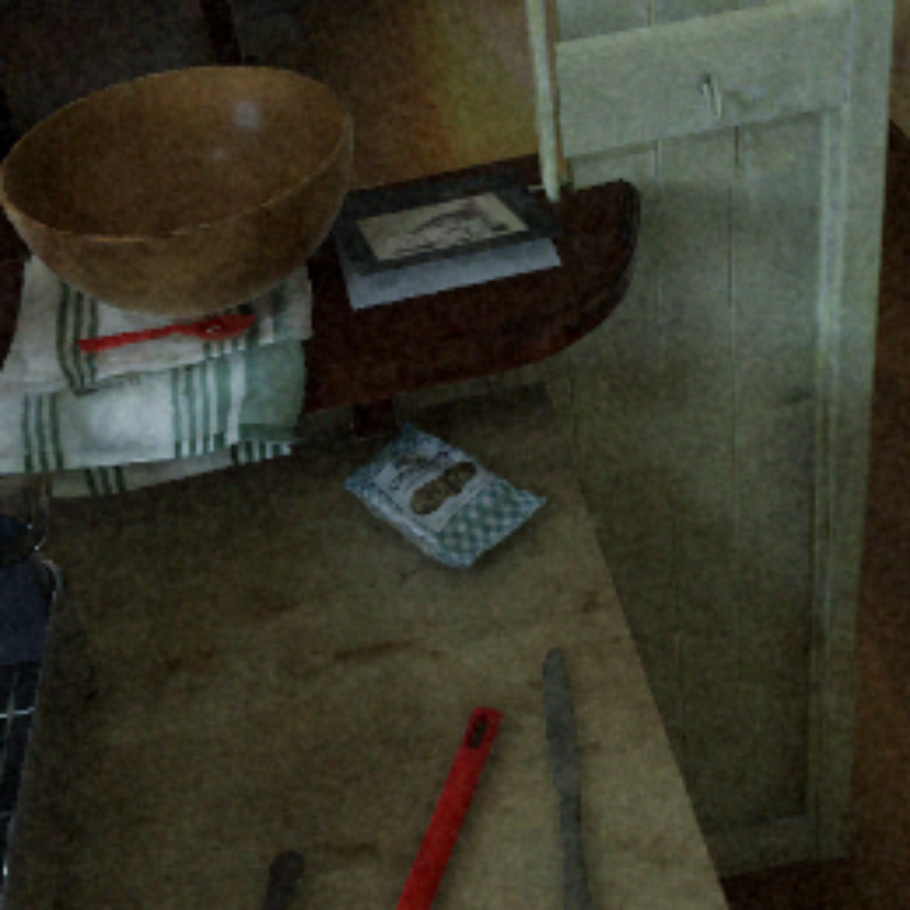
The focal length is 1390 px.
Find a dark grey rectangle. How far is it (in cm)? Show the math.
Pixel: (372, 250)
Opposite edges: (340, 255), (542, 211)
Size in the image = sqrt((542 - 340)^2 + (255 - 211)^2) = 207 px
Physical size ≈ 17.2 cm
Depth = focal length * physical size / size in the image = 1390 * 17.2 / 207 = 115.5 cm
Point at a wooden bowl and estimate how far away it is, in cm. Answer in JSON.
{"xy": [187, 166], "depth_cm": 123.3}
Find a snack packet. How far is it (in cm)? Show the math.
Pixel: (425, 467)
Opposite edges: (373, 458), (503, 536)
Size in the image = sqrt((503 - 373)^2 + (536 - 458)^2) = 152 px
Physical size ≈ 12.9 cm
Depth = focal length * physical size / size in the image = 1390 * 12.9 / 152 = 118.0 cm
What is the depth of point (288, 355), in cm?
106.4
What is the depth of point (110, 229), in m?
1.192
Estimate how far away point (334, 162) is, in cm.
105.1
